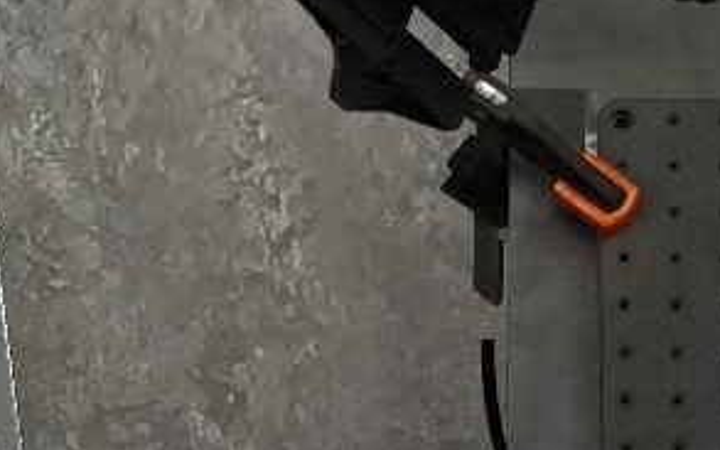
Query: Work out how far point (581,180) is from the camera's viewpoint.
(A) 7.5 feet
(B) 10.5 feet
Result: (A)
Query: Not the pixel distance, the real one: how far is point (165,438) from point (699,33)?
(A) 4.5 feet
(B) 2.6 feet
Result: (B)
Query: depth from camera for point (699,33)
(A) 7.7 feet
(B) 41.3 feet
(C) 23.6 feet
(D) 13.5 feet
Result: (A)
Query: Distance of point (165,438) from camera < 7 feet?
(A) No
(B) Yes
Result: (A)
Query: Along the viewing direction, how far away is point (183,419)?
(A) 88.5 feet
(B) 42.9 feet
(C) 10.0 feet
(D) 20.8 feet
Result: (C)
